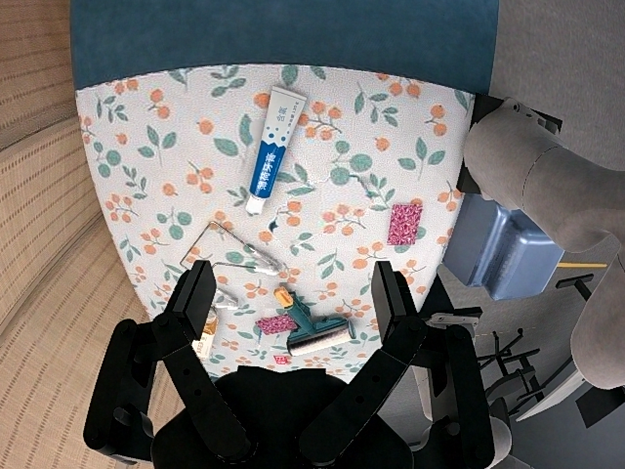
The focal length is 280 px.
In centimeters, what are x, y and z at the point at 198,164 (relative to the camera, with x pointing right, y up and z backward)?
(-18.4, 11.3, -41.6)

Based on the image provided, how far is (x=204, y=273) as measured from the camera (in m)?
0.130

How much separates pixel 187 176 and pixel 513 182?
1.602 feet

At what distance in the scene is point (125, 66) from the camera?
31.1cm

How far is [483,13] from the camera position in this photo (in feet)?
0.884

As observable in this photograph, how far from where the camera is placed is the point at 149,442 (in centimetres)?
6.4

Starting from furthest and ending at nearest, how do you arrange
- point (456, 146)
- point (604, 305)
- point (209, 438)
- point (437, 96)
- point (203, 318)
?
point (456, 146)
point (437, 96)
point (604, 305)
point (203, 318)
point (209, 438)

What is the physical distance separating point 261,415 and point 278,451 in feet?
0.044

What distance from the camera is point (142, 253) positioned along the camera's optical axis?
0.517 metres

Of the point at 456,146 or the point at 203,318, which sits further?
the point at 456,146

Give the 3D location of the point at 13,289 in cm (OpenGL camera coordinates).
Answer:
(-77.5, -14.3, -40.8)

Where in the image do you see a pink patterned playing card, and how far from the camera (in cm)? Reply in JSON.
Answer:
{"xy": [400, 226], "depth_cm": 48.2}

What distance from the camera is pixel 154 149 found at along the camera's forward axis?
15.53 inches

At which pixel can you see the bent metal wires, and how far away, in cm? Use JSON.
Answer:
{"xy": [273, 265], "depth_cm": 52.1}

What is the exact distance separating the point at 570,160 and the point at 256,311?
0.638m

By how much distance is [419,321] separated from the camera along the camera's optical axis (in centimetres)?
10.2

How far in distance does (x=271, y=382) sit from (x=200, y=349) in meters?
0.655

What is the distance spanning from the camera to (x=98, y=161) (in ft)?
1.299

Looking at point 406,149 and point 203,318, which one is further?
point 406,149
